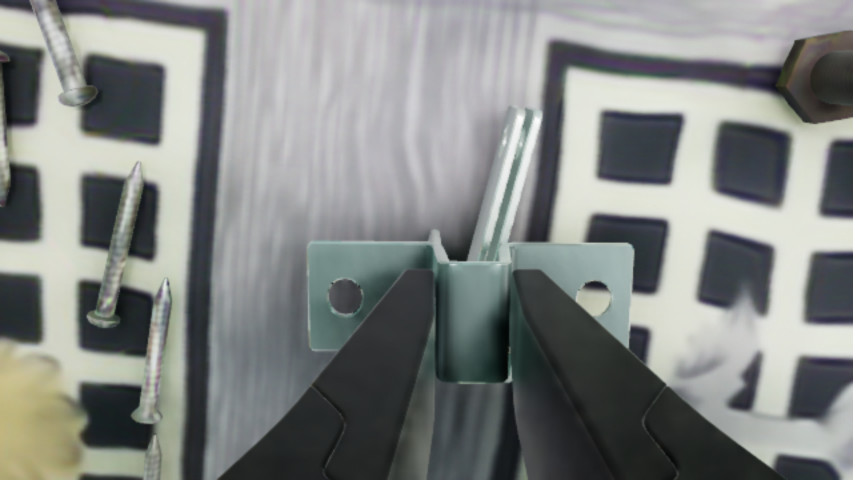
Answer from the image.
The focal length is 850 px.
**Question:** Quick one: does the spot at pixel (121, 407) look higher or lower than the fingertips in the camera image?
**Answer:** Lower.

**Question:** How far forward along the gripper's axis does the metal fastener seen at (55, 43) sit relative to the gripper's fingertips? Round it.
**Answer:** About 3 cm.

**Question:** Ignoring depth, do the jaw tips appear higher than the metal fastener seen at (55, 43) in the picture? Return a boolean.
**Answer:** False.

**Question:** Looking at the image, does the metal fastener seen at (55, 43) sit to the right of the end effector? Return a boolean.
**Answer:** False

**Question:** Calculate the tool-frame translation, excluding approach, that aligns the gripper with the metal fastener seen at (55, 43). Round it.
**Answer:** 7 cm to the left and 3 cm up.

